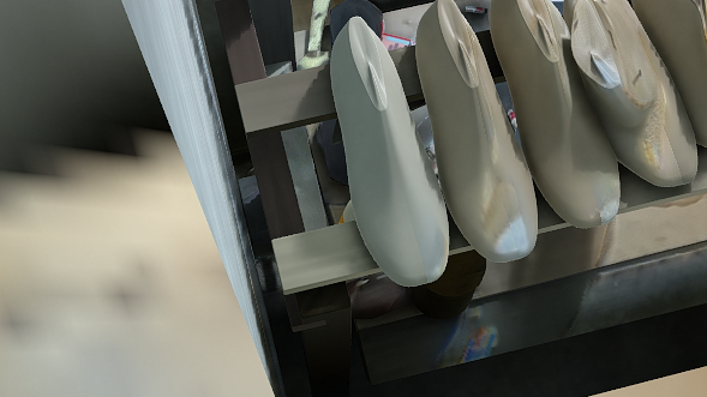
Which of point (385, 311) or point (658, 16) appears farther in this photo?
point (385, 311)

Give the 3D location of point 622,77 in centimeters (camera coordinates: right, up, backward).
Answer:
(23.9, 10.8, -93.0)

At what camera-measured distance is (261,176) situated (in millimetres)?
1015

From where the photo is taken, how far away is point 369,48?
0.940 metres

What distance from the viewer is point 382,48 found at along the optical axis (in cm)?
96.4

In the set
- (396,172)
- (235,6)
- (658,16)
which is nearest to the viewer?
(396,172)

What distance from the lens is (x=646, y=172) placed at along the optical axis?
3.132 ft

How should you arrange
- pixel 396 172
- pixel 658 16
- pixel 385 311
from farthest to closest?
1. pixel 385 311
2. pixel 658 16
3. pixel 396 172

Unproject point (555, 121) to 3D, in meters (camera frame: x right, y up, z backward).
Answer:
(0.182, 0.069, -0.946)

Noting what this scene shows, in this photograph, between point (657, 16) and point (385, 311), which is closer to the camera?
point (657, 16)

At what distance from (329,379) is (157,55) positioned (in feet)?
2.890

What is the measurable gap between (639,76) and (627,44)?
0.106 feet

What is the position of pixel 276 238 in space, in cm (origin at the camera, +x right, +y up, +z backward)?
(-7.3, -3.8, -99.4)

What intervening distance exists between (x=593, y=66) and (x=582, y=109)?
43 millimetres

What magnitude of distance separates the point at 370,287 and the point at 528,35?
1.215 ft

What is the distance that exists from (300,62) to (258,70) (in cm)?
23.3

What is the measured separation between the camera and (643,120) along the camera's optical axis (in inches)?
37.42

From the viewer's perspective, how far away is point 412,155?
0.940 m

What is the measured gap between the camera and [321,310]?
947 mm

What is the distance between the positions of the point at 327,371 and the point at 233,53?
1.267 feet

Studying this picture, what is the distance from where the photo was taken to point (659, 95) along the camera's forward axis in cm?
95.8

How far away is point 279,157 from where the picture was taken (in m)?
1.022
